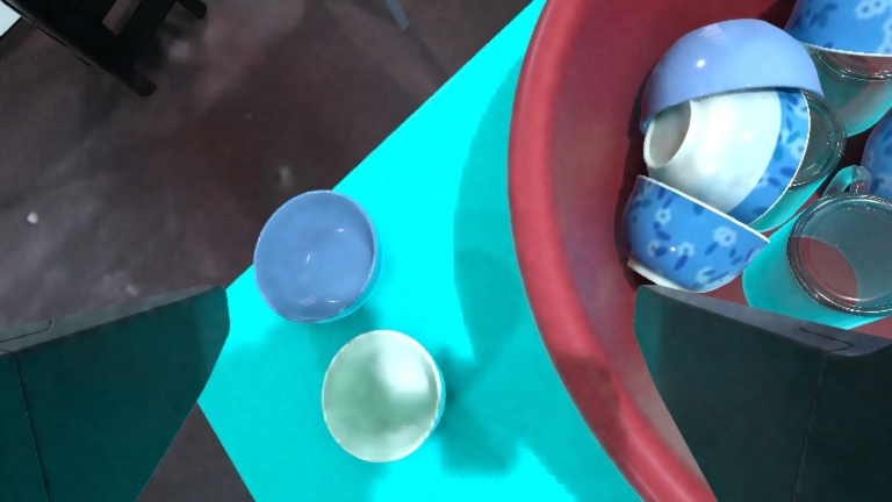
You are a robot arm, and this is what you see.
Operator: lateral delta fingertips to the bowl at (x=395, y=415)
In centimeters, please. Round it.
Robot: 3 cm to the left, approximately.
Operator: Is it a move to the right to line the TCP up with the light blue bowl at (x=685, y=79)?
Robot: Yep.
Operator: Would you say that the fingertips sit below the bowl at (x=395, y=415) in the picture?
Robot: Nope.
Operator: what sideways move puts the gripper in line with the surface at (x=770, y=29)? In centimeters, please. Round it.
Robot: Roughly 17 cm to the right for the surface at (x=770, y=29).
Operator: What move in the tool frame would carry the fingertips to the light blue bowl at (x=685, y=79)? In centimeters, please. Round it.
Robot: The TCP reaches the light blue bowl at (x=685, y=79) after a tool-frame translation of 13 cm to the right, 5 cm up and 20 cm forward.
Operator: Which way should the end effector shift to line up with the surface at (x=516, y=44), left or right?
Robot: Hmm, right.
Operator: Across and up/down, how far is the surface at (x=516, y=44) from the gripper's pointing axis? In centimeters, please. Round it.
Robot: The alignment correction needed for the surface at (x=516, y=44) in gripper coordinates is 6 cm to the right and 8 cm up.
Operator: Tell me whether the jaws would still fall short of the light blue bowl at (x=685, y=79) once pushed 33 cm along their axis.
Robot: Nope.
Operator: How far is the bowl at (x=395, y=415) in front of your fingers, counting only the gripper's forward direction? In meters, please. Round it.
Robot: 0.23 m or so.
